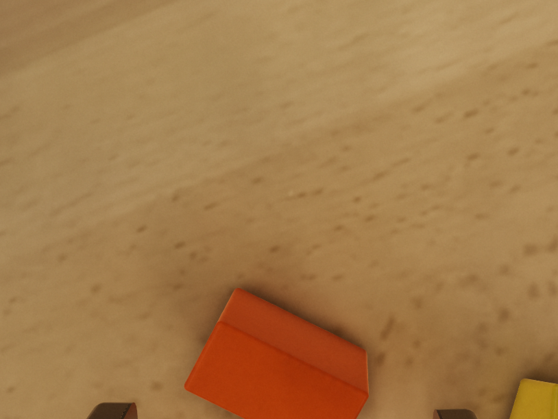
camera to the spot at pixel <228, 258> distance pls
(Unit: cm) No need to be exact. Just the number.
20
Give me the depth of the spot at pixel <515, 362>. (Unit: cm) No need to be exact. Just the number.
20
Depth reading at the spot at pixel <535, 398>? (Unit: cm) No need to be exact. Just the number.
18
